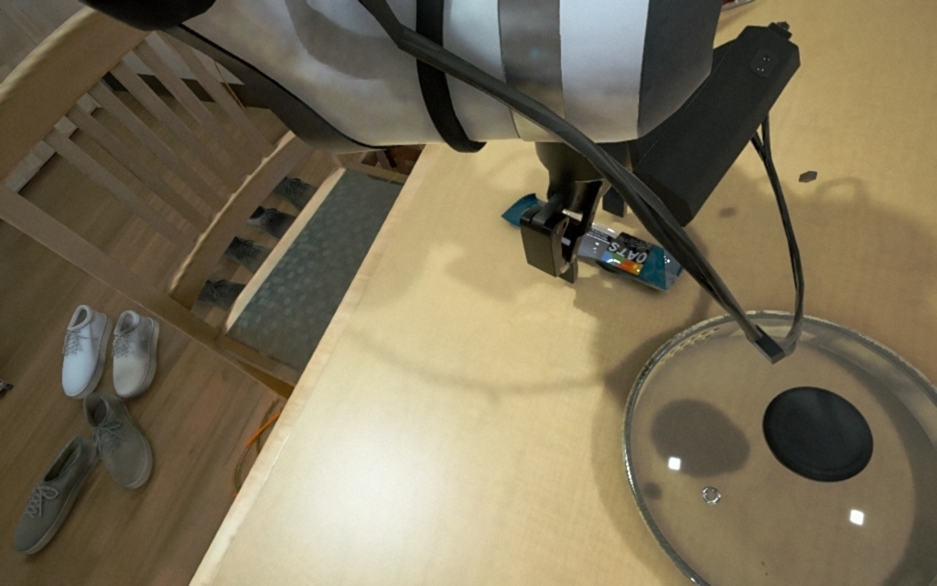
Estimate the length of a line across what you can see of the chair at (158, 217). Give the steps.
Actual span ≈ 36.5 cm
Edge pixels: (115, 290), (230, 96)
Span in the image = √((230 - 115)² + (290 - 96)²) = 226 px
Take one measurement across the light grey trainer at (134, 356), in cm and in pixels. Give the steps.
Actual span ≈ 23.7 cm
Edge pixels: (130, 399), (138, 314)
Span in the image = √((138 - 130)² + (399 - 314)²) = 85 px
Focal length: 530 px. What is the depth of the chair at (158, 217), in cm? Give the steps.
Depth = focal length × actual span / span in the image = 530 × 36.5 / 226 = 85.6 cm
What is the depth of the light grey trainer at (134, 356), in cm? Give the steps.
Depth = focal length × actual span / span in the image = 530 × 23.7 / 85 = 147.8 cm
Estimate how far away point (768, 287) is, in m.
0.43
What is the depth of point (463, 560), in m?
0.38
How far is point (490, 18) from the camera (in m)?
0.17
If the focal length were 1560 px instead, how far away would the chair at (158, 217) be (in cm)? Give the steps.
Depth = focal length × actual span / span in the image = 1560 × 36.5 / 226 = 251.9 cm
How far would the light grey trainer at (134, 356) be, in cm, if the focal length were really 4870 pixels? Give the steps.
Depth = focal length × actual span / span in the image = 4870 × 23.7 / 85 = 1357.9 cm
